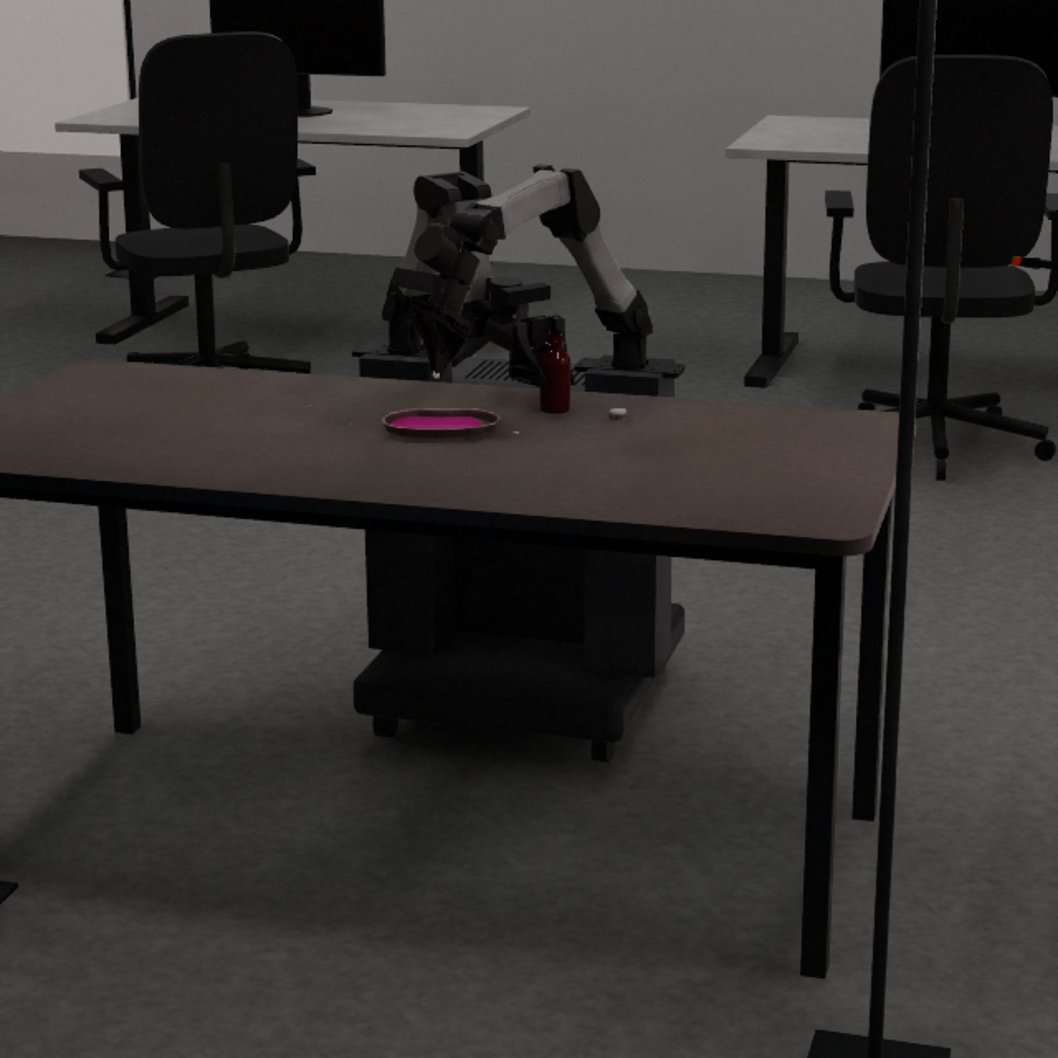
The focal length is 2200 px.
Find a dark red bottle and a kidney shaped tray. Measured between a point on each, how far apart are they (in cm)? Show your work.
Dark red bottle: pixel (559, 379), depth ≈ 378.9 cm
Kidney shaped tray: pixel (491, 425), depth ≈ 369.2 cm
Difference in the image plane ≈ 14.2 cm
Depth difference = 378.9 - 369.2 = 9.7 cm
Total distance = sqrt(difference in the image plane^2 + depth difference^2) = sqrt(14.2^2 + 9.7^2) = 17.2 cm
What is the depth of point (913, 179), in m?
2.755
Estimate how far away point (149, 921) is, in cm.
363.7
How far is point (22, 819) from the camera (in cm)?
399.9
